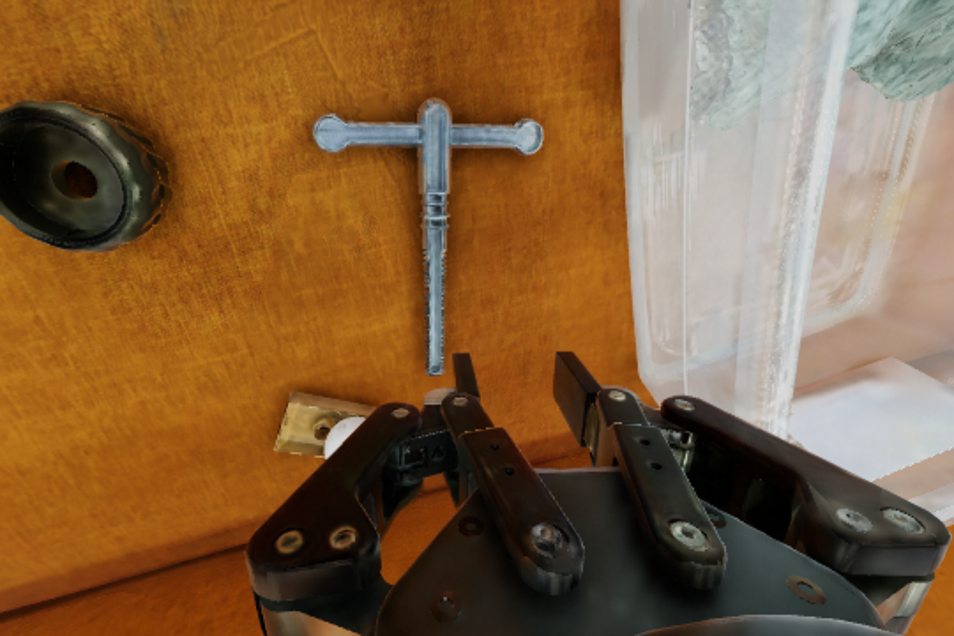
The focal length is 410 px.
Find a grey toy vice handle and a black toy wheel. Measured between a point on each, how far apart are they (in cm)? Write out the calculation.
Grey toy vice handle: pixel (329, 128), depth ≈ 19.4 cm
Black toy wheel: pixel (30, 184), depth ≈ 16.4 cm
Offset in the image plane ≈ 11.8 cm
Depth offset = 19.4 − 16.4 = 3.0 cm
Distance = √(offset in the image plane² + depth offset²) = √(11.8² + 3.0²) = 12.2 cm
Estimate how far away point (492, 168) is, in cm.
22.3
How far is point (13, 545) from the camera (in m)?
0.254
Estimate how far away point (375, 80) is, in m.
0.195
